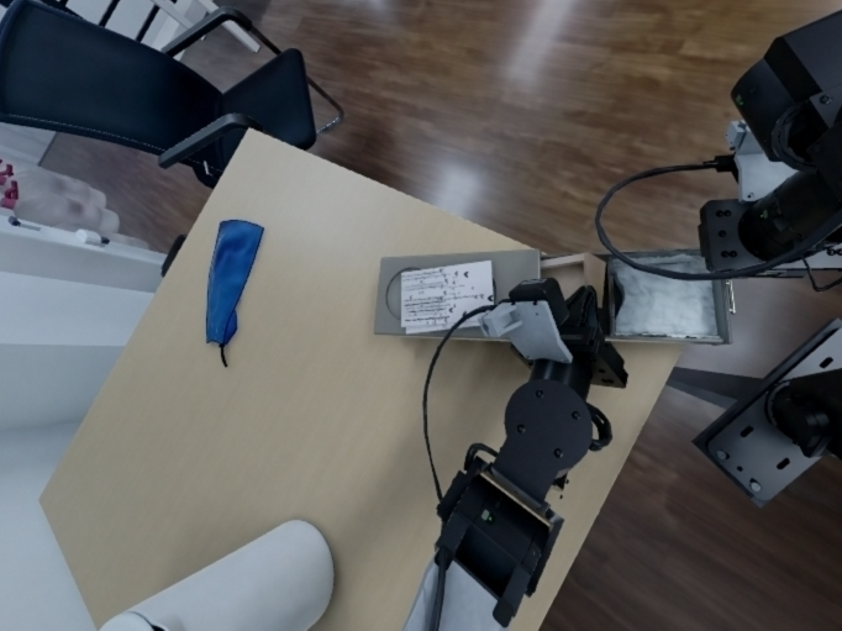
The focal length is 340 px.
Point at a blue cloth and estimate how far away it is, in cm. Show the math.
Position in the image: (232, 254)
Edge pixels: (210, 341), (243, 221)
Size in pixels = √((243 - 210)² + (341 - 221)²) = 124 px
Real size ≈ 26.6 cm
Distance = focal length · real size / size in pixels = 340 · 26.6 / 124 = 72.9 cm
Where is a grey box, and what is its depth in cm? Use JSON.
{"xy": [524, 264], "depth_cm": 44.5}
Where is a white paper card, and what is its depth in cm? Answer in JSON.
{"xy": [435, 295], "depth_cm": 47.2}
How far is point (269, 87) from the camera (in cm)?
138.4
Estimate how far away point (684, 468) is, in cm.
99.3
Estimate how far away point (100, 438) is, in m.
0.772
